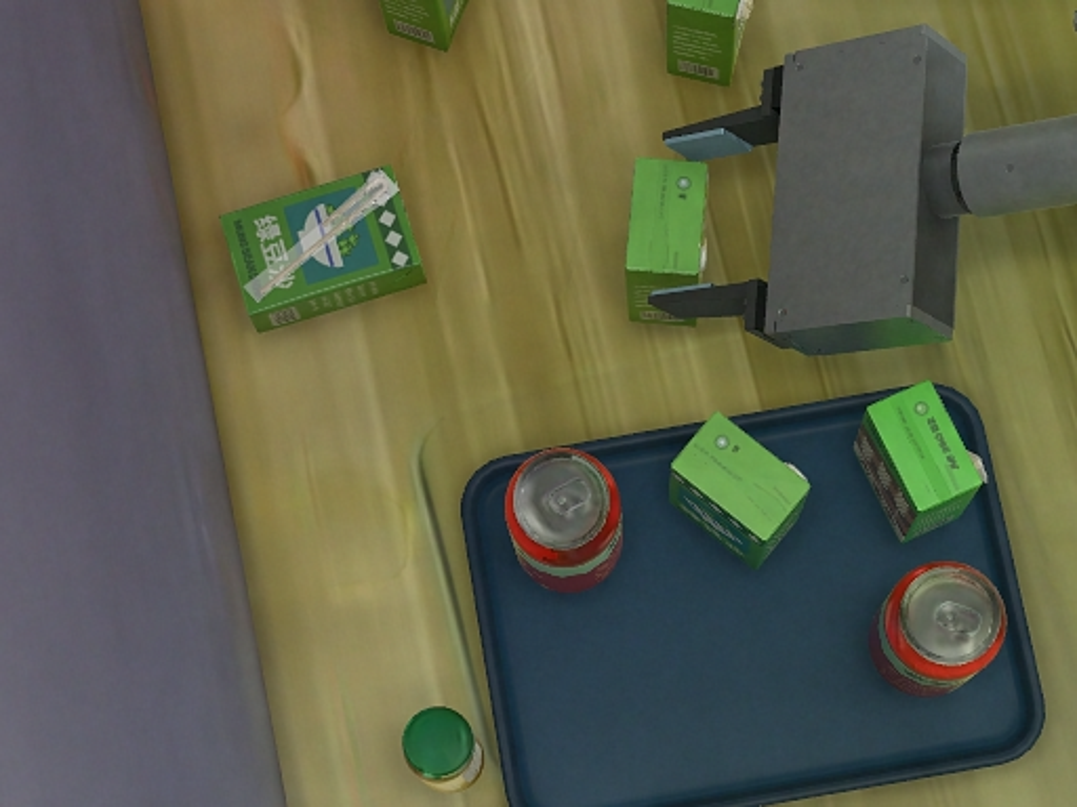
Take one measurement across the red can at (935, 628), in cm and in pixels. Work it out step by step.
Real size ≈ 5.9 cm
Endpoints: (894, 586), (977, 670)
Apparent size = √((977 - 894)² + (670 - 586)²) = 118 px
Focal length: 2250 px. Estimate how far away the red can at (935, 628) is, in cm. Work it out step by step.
Distance = focal length · real size / apparent size = 2250 · 5.9 / 118 = 112.5 cm
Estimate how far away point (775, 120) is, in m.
1.168
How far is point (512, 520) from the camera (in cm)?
116.6
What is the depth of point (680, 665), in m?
1.245
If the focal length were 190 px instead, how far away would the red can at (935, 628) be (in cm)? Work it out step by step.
Distance = focal length · real size / apparent size = 190 · 5.9 / 118 = 9.5 cm
